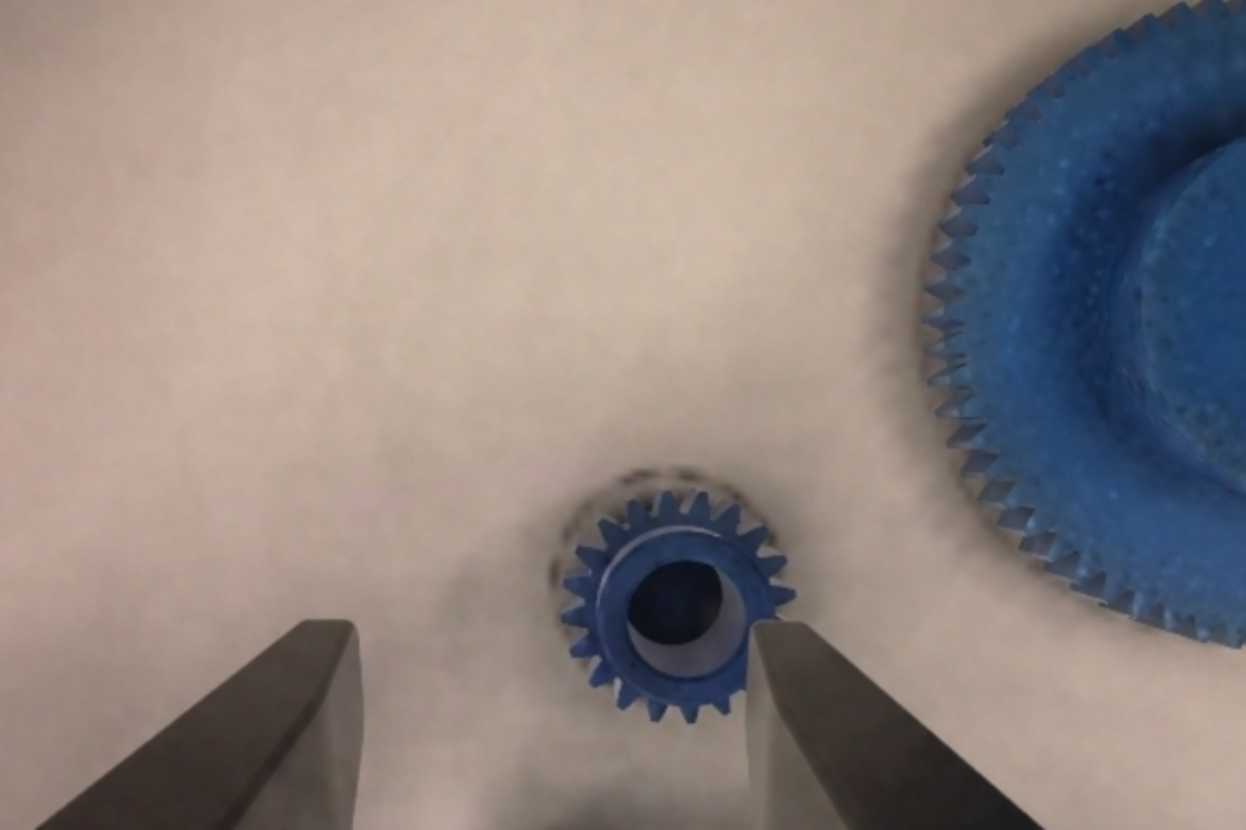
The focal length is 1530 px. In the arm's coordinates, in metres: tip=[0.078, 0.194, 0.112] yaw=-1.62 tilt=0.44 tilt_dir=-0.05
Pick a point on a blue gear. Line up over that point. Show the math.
Blue gear: at (641, 543)
Spot straight below the gripper: (560, 627)
Error right in the image ≈ 0.008 m
Error up in the image ≈ 0.009 m
Image right, in the arm's axes = (cos(yaw), sin(yaw)) = (cos(-1.62), sin(-1.62)) = (-0.049, -0.999)
Image up, in the arm's axes = (-sin(yaw), cos(yaw)) = (0.999, -0.049)
Move = error right × image right + error up × image up = 0.008 × (-0.049, -0.999) + 0.009 × (0.999, -0.049) = (0.009, -0.008) m
Target = tip + move = (0.078, 0.194) + (0.009, -0.008) = (0.087, 0.186) m
Length of the move = √(0.009² + (-0.008)²) = 0.012 m
Lined up before moving (within 0.02 m)? 0.012 < 0.02, so yes
